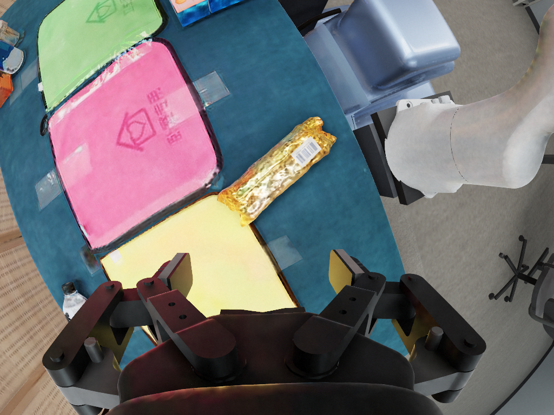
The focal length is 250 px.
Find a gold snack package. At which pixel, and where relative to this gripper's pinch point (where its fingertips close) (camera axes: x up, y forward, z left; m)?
(297, 146), offset (0.120, 0.183, -0.039)

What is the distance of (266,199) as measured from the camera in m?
0.331

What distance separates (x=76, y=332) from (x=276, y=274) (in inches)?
14.20

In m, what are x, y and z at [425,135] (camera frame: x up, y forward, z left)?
(0.100, 0.291, -0.207)

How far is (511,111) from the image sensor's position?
0.478ft

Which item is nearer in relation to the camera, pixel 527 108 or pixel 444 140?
pixel 527 108

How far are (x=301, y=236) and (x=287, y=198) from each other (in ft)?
0.222

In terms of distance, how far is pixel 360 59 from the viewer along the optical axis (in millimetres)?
481

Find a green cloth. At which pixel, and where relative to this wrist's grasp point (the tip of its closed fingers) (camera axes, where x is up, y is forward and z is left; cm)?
(70, 29), offset (40.7, 13.5, 42.3)

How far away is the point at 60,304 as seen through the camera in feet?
1.198

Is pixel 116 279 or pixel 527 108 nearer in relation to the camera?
pixel 527 108

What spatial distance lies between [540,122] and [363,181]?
0.298m

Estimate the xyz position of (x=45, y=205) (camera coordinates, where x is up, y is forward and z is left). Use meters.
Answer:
(0.004, 0.337, 0.459)

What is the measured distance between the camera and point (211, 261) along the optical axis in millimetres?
387

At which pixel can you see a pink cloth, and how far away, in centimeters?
(145, 116), 34.3 centimeters

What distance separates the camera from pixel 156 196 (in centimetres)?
36.3

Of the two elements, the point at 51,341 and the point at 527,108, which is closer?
the point at 527,108

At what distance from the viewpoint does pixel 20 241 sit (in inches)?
21.57

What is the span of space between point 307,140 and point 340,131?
8.7 centimetres

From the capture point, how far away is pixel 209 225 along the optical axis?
1.243ft
